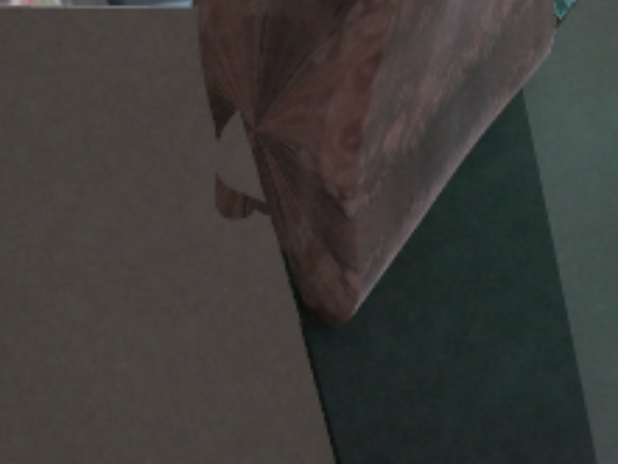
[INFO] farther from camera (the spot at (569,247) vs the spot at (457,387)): The spot at (569,247)
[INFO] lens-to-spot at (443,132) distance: 640 mm
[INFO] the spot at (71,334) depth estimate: 607 mm
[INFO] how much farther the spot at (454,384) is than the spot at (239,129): 143 mm
